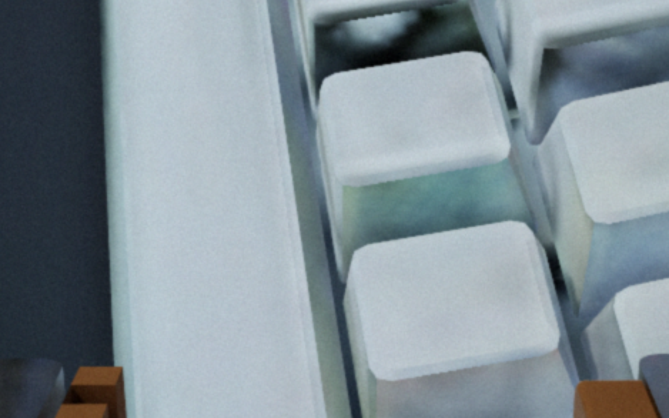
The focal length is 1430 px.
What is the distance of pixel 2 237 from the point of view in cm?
15.4

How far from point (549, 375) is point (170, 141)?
0.04m

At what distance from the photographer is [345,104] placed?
0.12 metres

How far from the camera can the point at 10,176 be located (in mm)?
158

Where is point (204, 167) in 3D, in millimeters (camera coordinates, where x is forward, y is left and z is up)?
(121, 11, 3)

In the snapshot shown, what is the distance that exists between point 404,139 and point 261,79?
0.02 metres

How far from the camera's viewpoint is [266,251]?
0.12m

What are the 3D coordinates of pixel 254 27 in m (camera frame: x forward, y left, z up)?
(0.129, 0.007, 0.016)

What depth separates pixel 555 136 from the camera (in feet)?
0.38

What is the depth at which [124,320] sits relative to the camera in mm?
131

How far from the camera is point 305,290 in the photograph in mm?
112

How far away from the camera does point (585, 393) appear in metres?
0.06

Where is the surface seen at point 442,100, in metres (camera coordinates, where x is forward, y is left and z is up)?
(0.118, -0.009, 0.009)

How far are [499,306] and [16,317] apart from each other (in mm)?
61

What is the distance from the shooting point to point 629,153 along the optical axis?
11.0cm
